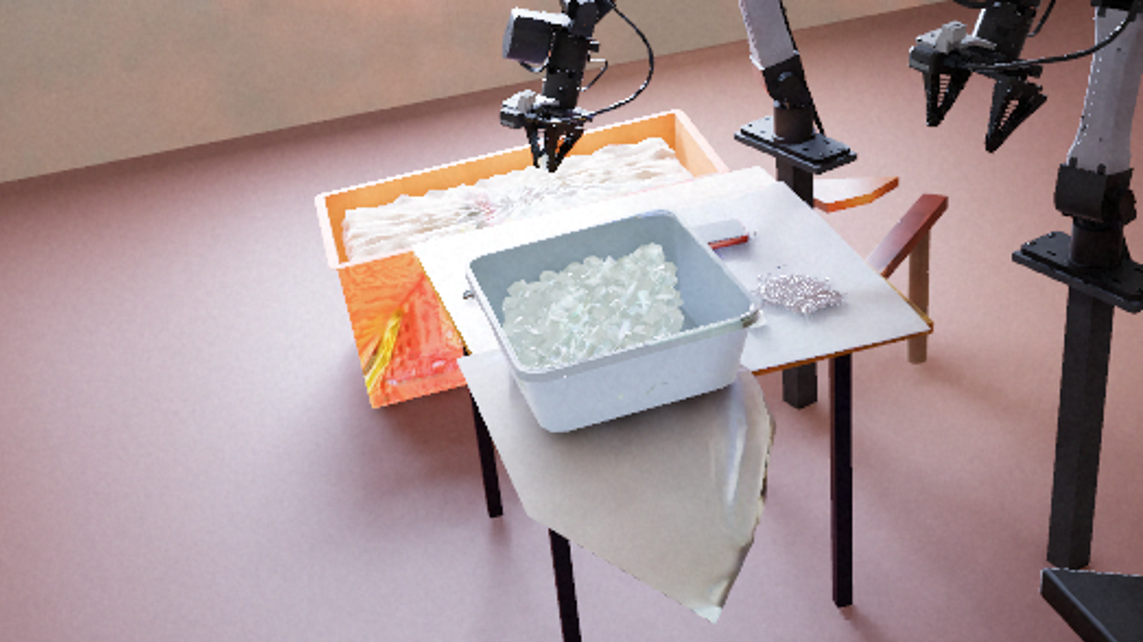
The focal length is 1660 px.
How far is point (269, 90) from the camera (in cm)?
433.2
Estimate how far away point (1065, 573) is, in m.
2.271
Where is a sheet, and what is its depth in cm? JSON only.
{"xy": [621, 505], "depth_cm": 188.8}
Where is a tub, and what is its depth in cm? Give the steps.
Pixel: (656, 324)
Edges: (500, 348), (740, 281)
Size in the image = √((740 - 500)² + (348 - 281)²) = 249 px
Actual size ≈ 30.7 cm
Depth = focal length × actual size / size in the image = 1660 × 30.7 / 249 = 204.7 cm
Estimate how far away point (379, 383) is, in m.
3.085
